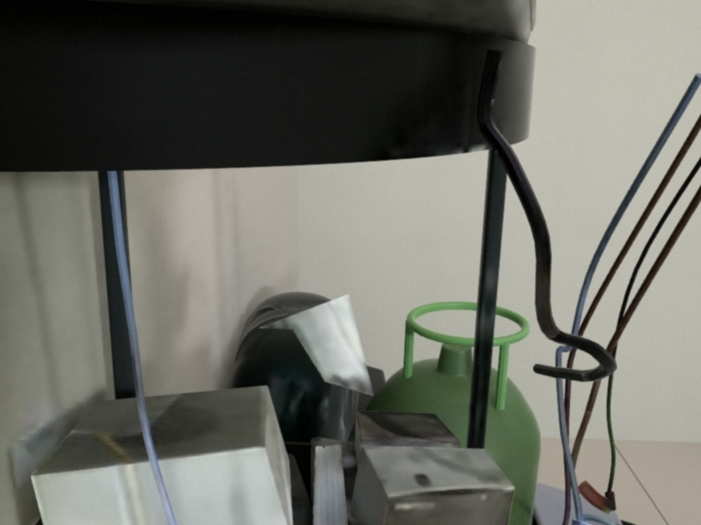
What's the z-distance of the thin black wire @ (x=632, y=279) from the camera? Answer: Around 45.5 centimeters
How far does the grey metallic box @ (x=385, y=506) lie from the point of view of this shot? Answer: Around 38.1 centimeters
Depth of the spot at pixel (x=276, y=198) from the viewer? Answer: Around 133.1 centimeters
